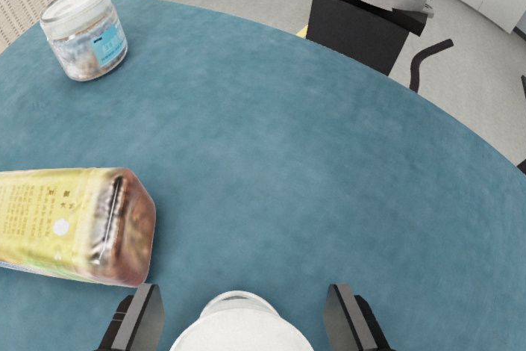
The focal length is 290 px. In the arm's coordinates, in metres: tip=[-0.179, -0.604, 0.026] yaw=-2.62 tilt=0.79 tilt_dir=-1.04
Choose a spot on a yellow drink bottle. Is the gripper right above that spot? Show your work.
Yellow drink bottle: at (43, 212)
Spot straight below the gripper: (244, 301)
Error right in the picture ≈ -0.105 m
Error up in the picture ≈ 0.037 m
Picture right, in the arm's axes = (cos(yaw), sin(yaw)) = (cos(-2.62), sin(-2.62)) = (-0.867, -0.498)
Picture up, in the arm's axes = (-sin(yaw), cos(yaw)) = (0.498, -0.867)
Move = error right × picture right + error up × picture up = -0.105 × (-0.867, -0.498) + 0.037 × (0.498, -0.867) = (0.109, 0.020) m
Target = tip + move = (-0.179, -0.604) + (0.109, 0.020) = (-0.070, -0.584) m
Length of the move = √(0.109² + 0.020²) = 0.111 m
Lined up (within 0.02 m)? 0.111 ≥ 0.02, so no
